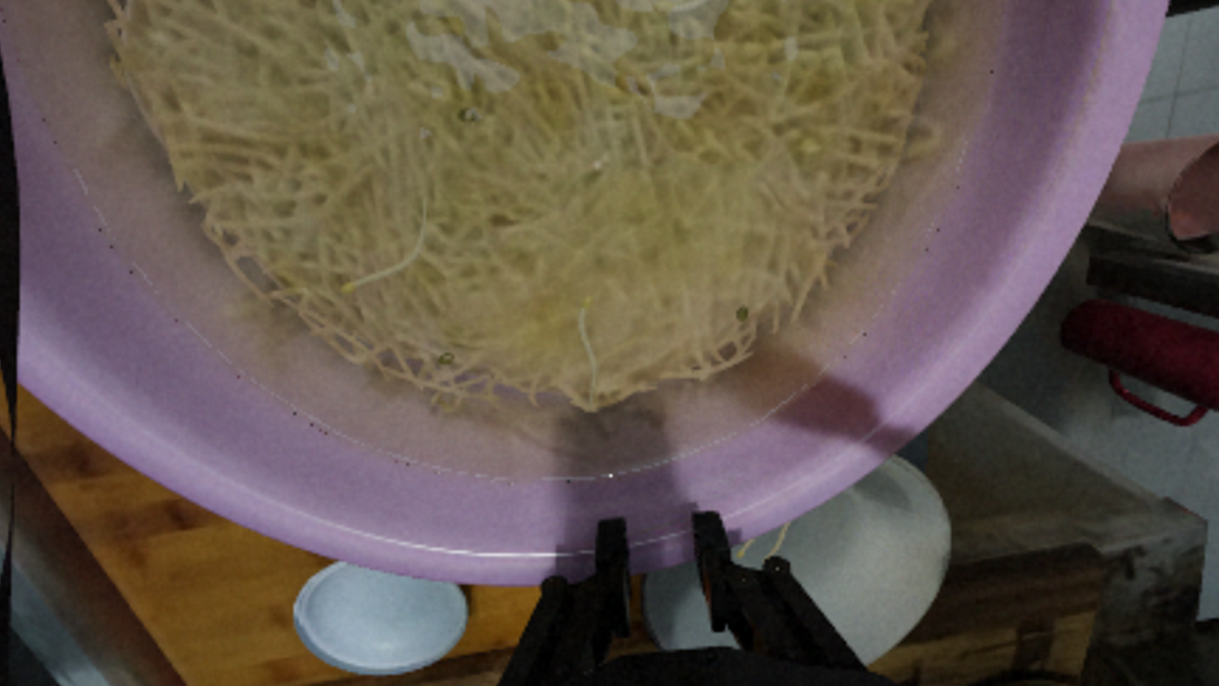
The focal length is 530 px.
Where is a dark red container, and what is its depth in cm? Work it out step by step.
Location: (1127, 348)
Opposite edges: (1148, 414), (1175, 319)
Size in pixels = √((1175 − 1148)² + (414 − 319)²) = 99 px
True size ≈ 19.4 cm
Distance = focal length × true size / size in pixels = 530 × 19.4 / 99 = 103.9 cm
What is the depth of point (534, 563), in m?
0.194
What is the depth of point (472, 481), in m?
0.216
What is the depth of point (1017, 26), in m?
0.167
